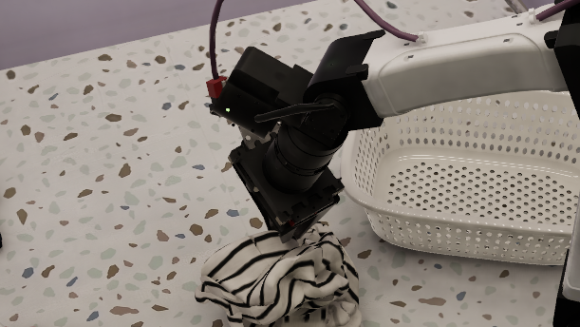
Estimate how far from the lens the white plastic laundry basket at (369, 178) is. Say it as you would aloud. One hundred thirty-seven centimetres
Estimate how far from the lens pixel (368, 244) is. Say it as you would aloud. One hundred thirty-four centimetres
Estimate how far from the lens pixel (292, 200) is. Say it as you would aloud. One hundred thirteen centimetres
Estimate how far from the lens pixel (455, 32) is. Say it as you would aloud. Ninety-five centimetres
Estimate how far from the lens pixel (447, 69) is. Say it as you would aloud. Ninety-four centimetres
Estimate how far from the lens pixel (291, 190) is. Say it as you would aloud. One hundred twelve centimetres
